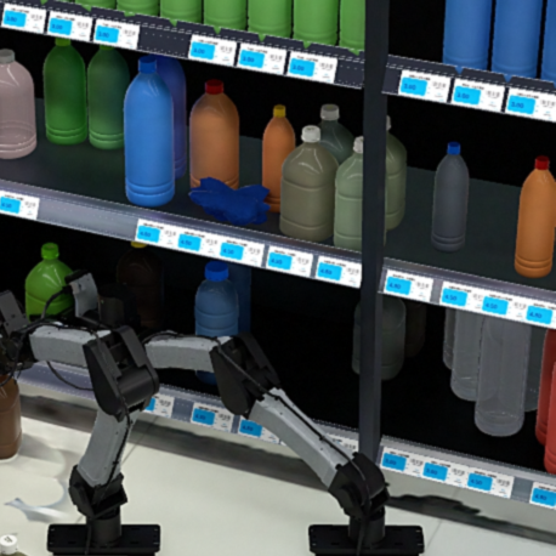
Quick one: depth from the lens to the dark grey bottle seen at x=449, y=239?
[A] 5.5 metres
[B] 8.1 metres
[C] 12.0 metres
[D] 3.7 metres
D
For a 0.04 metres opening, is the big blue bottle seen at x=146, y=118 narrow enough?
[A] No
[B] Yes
A
